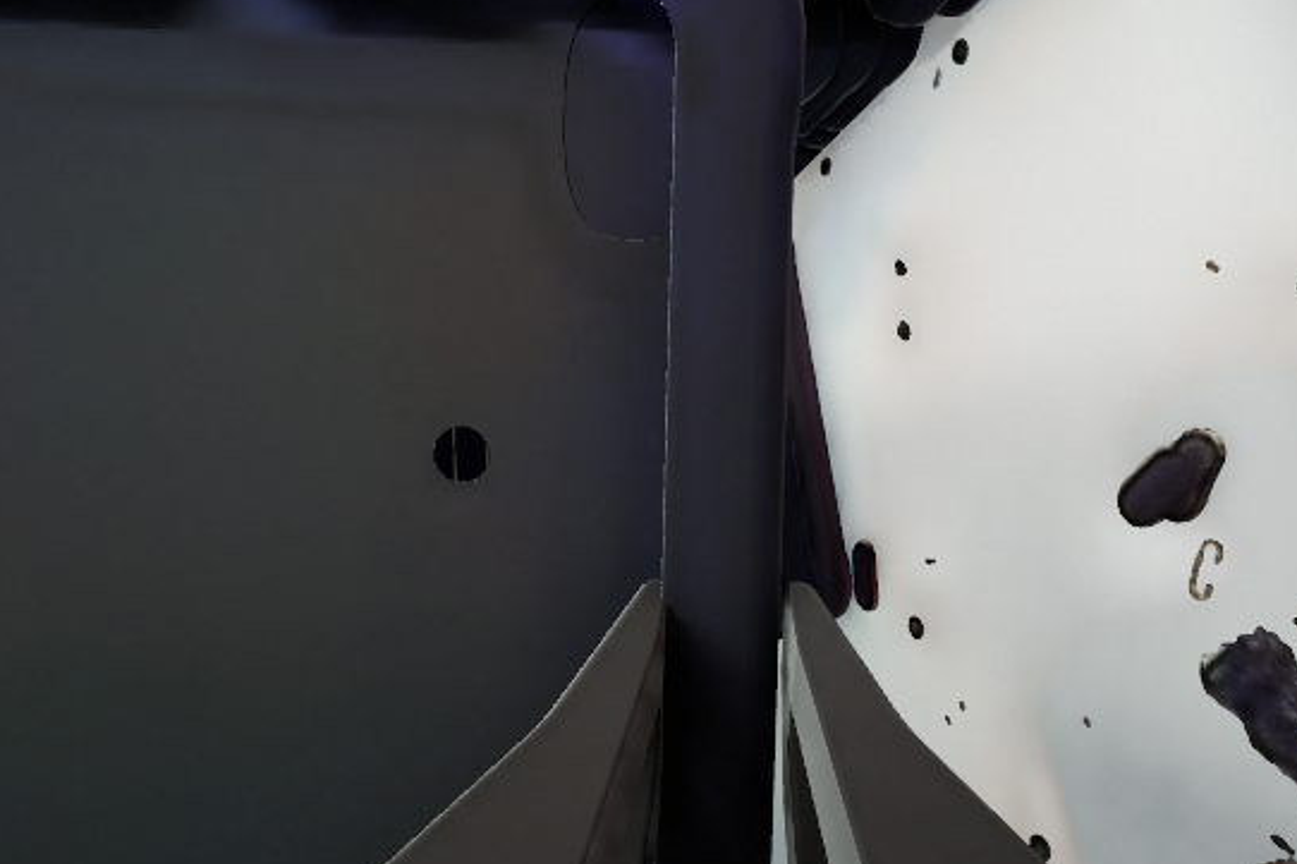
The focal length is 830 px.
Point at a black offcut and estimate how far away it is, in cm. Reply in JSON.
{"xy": [1157, 496], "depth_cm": 24.4}
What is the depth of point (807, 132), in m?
0.383
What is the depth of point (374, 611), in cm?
10.9
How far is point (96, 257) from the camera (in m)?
0.105
